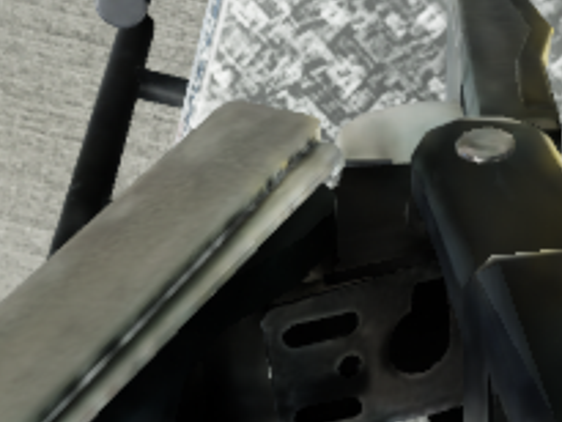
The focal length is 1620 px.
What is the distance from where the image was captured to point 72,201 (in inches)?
16.40

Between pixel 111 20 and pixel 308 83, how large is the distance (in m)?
0.147

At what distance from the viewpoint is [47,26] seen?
1161mm

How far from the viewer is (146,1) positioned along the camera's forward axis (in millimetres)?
347

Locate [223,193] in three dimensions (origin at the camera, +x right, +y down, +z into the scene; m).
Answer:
(-0.004, -0.001, 0.115)

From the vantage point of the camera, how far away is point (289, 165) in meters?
0.120

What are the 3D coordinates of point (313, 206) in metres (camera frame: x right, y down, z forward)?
(0.003, 0.000, 0.124)

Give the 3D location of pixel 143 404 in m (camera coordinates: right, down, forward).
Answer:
(-0.009, 0.013, 0.108)

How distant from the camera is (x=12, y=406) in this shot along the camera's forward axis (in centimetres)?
9.6

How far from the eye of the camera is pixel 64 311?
104 mm

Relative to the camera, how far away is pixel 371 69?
8.21 inches

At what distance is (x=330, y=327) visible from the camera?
0.125 m

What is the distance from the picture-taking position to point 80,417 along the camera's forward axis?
0.326ft
